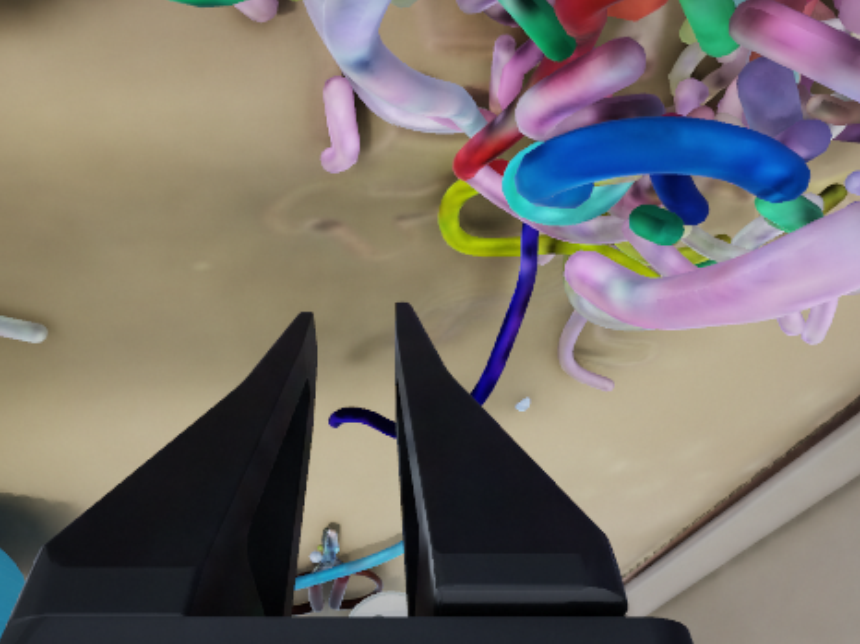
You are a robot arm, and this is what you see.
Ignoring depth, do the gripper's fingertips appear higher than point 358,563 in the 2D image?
yes
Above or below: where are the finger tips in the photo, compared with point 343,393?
above
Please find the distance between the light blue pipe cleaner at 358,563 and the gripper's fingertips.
28.7 cm
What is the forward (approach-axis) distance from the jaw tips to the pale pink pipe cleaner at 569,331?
7.5 cm
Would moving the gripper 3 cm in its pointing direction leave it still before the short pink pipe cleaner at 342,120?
yes
